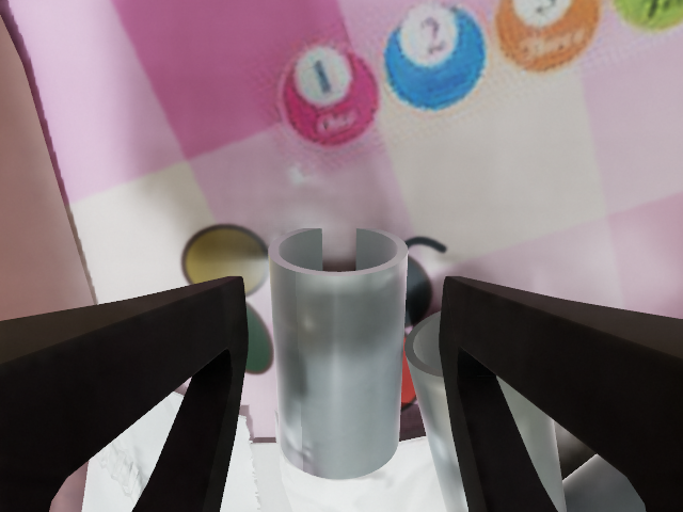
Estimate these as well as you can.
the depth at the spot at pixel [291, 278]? approx. 9.2 cm
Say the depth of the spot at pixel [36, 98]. approx. 10.2 cm
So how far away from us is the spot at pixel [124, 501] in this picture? approx. 12.5 cm
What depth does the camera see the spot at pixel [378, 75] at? approx. 9.9 cm
